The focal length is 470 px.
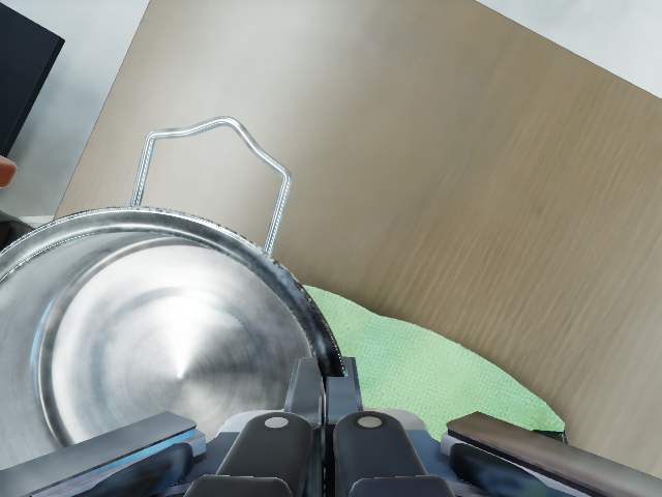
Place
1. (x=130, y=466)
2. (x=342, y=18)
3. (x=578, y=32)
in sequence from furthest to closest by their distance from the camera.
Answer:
1. (x=578, y=32)
2. (x=342, y=18)
3. (x=130, y=466)

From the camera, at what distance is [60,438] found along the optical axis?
14.0cm

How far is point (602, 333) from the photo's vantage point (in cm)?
22.0

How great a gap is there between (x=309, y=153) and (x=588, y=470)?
0.172 metres

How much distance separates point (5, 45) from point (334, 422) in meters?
0.888

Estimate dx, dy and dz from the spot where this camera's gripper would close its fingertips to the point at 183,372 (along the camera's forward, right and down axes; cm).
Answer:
(1.4, -4.2, -0.3)

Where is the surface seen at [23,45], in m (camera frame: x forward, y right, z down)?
(0.728, -0.479, -0.316)

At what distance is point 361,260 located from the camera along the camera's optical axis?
21.6 centimetres

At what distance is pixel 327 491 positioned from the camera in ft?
0.287

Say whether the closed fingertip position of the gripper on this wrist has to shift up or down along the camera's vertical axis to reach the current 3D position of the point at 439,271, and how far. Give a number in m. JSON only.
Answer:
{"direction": "up", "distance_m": 0.028}

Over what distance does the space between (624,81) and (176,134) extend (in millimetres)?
202

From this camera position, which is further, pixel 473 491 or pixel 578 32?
pixel 578 32

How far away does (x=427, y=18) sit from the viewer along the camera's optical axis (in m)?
0.207

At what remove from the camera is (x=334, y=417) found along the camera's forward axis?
8.7 cm

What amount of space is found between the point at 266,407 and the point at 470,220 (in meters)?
0.128

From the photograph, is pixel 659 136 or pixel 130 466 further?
pixel 659 136

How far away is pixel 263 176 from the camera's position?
0.213 meters

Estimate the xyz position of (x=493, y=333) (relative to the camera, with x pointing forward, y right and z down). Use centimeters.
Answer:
(22.0, 7.7, 4.0)

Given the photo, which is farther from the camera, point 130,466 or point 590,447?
point 590,447

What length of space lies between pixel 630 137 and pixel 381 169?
0.374 ft

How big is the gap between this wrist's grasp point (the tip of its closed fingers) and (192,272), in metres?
0.052

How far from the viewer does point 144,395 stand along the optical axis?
13.9 cm

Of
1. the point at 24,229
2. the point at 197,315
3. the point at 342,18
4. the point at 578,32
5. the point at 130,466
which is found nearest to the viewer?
the point at 130,466

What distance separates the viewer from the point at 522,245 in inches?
8.52

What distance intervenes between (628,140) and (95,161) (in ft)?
0.792

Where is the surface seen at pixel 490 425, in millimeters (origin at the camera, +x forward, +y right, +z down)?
(75, 26, 28)

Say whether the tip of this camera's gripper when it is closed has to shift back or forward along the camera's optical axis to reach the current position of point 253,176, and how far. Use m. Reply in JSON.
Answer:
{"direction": "forward", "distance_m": 0.089}
